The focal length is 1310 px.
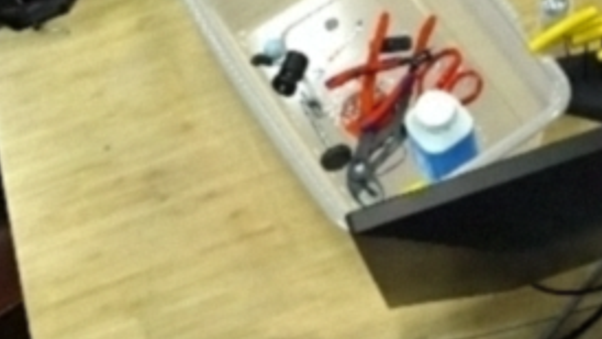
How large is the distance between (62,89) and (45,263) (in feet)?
0.709

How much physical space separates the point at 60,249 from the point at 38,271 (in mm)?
33

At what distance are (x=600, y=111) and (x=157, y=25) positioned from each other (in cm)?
53.6

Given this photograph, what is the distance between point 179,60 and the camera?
1541mm

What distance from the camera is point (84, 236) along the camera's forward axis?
4.813ft

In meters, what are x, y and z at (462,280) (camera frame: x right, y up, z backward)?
(0.136, -0.093, -1.098)

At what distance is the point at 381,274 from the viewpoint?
1052mm

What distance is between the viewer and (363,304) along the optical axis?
1.371 meters

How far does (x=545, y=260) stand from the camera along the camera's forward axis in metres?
1.046

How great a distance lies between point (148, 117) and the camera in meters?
1.516

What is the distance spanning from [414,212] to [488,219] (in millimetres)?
67

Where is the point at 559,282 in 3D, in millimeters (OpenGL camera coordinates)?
(266, -117, -1340)

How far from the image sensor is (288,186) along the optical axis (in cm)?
144.5

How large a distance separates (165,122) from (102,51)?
131mm

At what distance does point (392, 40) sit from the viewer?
4.880 feet

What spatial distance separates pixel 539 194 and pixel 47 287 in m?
0.713

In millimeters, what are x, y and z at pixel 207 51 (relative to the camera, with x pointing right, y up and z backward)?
(-109, 138, -1538)

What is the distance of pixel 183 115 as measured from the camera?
59.38 inches
